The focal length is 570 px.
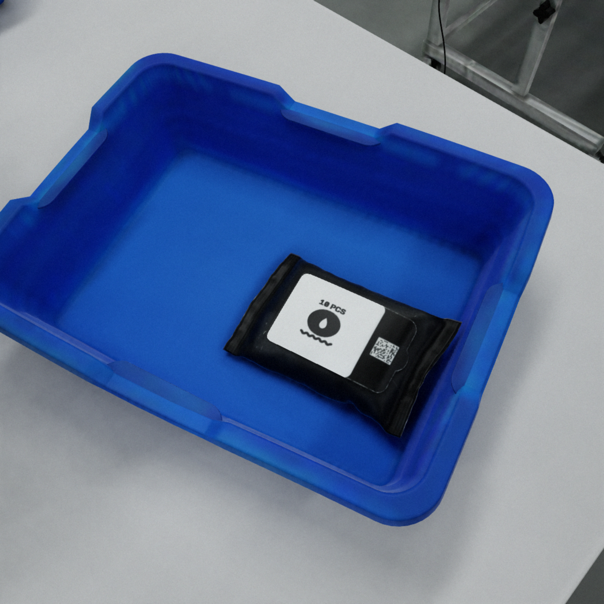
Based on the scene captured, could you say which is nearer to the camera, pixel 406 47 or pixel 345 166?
pixel 345 166

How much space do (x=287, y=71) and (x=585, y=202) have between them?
283 mm

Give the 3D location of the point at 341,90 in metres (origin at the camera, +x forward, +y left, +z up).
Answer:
(0.516, -0.036, 0.190)

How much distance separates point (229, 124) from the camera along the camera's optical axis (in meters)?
0.448

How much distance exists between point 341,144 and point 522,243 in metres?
0.147

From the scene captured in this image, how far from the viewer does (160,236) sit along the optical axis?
0.453 m

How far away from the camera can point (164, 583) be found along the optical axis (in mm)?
343

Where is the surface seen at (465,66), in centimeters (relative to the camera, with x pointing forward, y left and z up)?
(143.3, -40.7, 58.8)

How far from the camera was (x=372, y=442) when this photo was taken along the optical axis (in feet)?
1.214

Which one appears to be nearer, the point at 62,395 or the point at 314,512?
the point at 314,512

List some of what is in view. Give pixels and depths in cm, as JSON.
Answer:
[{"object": "black package", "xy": [350, 361], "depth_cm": 36.4}, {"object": "table", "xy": [470, 71], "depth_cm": 143.2}]

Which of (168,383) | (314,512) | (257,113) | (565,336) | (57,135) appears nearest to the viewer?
(168,383)

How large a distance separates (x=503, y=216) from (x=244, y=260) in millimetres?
189

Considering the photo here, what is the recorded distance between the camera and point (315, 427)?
377mm

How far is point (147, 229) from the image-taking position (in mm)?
457

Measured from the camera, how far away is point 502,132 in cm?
48.3

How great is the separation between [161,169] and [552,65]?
56.98 inches

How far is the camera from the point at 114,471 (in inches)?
14.76
